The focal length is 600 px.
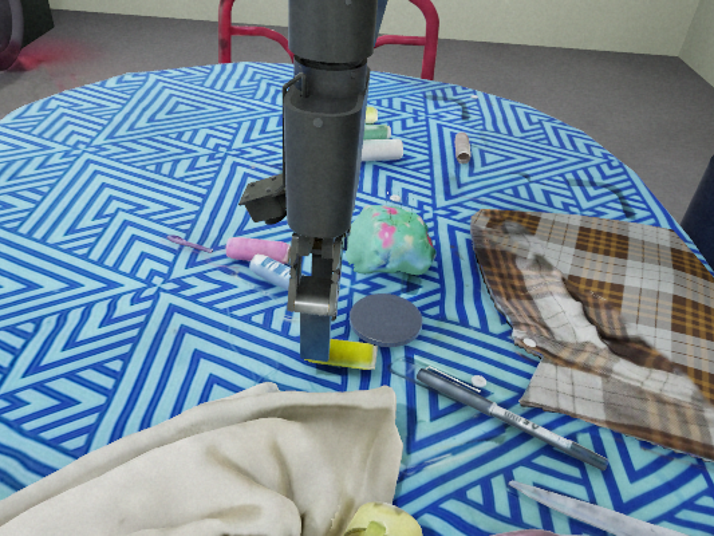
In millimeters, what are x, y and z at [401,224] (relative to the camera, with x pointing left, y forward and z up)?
(-43, 592, 43)

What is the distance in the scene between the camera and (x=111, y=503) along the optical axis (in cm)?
30.4

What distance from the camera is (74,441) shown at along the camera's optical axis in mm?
416

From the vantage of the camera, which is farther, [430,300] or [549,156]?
[549,156]

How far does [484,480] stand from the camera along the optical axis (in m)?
0.415

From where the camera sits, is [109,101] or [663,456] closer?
[663,456]

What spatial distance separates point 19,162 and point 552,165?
2.181 ft

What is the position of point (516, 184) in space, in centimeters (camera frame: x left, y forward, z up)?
(-19.7, 75.2, 10.4)

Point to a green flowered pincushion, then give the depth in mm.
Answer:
(413, 257), 578 mm

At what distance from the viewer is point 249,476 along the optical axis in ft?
1.110

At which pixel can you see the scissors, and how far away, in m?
(604, 517), 0.395 m

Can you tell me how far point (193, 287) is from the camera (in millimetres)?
555

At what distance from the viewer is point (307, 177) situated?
341mm

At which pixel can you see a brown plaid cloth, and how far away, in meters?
(677, 330), 0.539 meters

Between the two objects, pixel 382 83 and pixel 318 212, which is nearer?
pixel 318 212

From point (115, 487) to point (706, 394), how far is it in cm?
43.6

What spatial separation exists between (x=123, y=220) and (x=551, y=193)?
1.624 ft

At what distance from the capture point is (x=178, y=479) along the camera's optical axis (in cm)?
32.1

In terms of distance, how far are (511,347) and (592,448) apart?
0.107m

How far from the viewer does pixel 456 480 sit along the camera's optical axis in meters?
0.414
